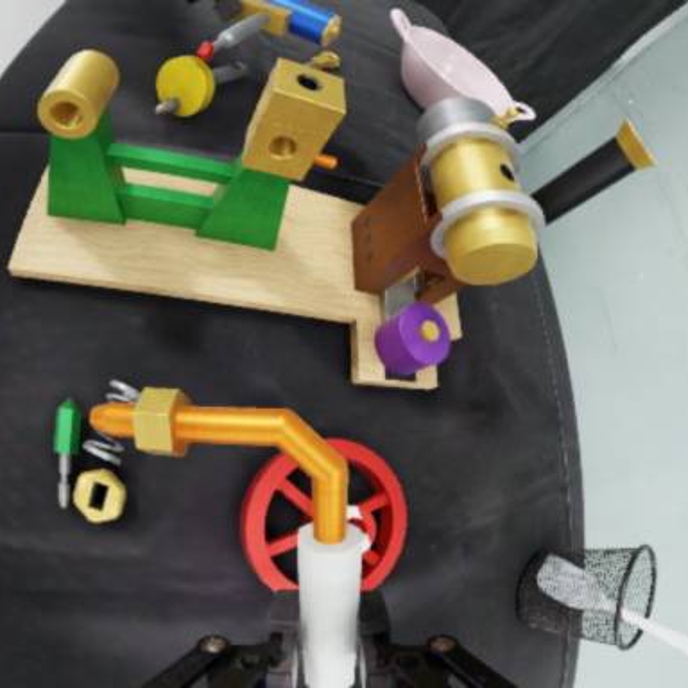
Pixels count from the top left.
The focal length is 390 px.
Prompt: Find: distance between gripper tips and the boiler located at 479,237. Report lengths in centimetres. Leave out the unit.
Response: 16.6

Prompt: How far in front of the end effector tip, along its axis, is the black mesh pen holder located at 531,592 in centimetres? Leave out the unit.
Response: 16.8

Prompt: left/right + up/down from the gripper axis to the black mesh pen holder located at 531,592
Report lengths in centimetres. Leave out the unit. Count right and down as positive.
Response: (+16.9, +11.4)

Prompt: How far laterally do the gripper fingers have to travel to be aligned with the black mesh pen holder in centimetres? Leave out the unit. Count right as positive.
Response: +16.9

